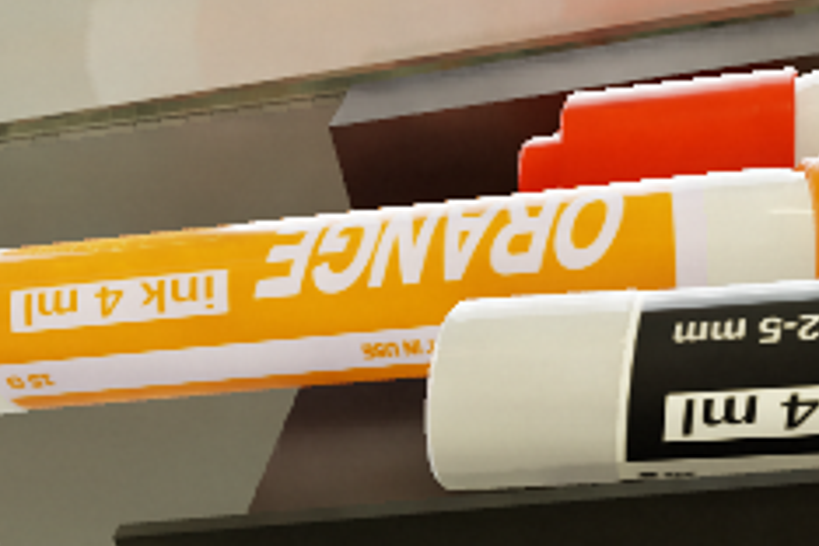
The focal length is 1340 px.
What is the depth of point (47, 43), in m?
0.165
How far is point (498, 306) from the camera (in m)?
0.109
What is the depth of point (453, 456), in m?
0.108
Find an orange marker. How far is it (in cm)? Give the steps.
Position in the image: (50, 323)
Edges: (317, 217), (335, 384)
Span in pixels = √((335 - 317)² + (384 - 217)²) = 168 px
Real span ≈ 1.7 cm
Depth = focal length · real span / span in pixels = 1340 · 1.7 / 168 = 13.6 cm
